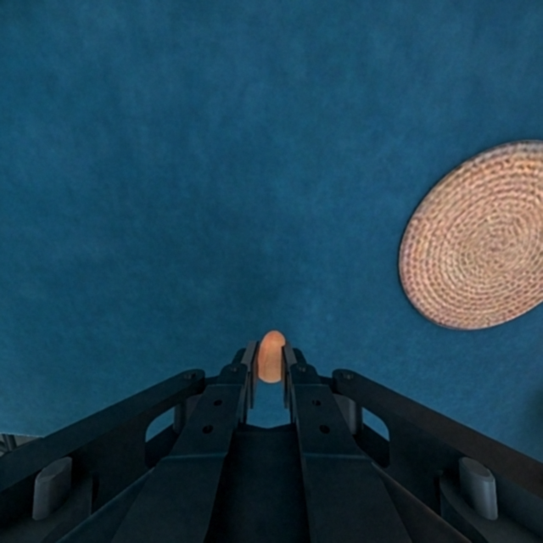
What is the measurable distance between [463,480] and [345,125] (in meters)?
0.18

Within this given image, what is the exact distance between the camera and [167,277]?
0.17m

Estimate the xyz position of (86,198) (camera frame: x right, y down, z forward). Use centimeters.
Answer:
(-15.8, -6.2, 14.6)

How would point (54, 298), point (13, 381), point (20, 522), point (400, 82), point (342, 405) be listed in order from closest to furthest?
point (20, 522), point (342, 405), point (400, 82), point (54, 298), point (13, 381)

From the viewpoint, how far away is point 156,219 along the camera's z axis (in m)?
0.15

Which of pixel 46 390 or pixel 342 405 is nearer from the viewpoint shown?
pixel 342 405

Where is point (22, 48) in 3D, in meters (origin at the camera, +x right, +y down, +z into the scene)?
(-0.175, -0.156, 0.120)

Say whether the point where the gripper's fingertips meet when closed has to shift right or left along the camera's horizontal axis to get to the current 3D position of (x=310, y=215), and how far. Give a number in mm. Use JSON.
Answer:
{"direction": "right", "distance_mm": 36}

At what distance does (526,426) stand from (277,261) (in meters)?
0.39

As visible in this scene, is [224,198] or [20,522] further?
[224,198]

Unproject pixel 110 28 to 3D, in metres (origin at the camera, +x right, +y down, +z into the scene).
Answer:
(-0.110, -0.166, 0.117)

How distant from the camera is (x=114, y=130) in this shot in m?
0.13

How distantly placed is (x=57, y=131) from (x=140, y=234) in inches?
3.65

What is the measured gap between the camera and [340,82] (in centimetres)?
12.4

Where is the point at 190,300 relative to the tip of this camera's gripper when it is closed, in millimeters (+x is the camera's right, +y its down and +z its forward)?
(-81, -30, 56)

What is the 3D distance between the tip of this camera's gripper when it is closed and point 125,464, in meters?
0.08

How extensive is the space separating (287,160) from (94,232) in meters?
0.18

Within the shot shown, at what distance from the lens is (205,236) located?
0.507 ft

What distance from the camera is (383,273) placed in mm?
164

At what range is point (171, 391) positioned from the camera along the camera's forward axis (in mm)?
63

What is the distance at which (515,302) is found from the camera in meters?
0.17

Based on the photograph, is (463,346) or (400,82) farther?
(463,346)

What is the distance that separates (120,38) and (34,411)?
1.316 feet

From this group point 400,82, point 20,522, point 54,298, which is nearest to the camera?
point 20,522

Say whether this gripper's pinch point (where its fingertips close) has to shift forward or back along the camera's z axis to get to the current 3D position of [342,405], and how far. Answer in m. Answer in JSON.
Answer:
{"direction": "back", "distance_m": 0.048}

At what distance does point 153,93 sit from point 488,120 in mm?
253

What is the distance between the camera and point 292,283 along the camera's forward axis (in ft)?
0.55
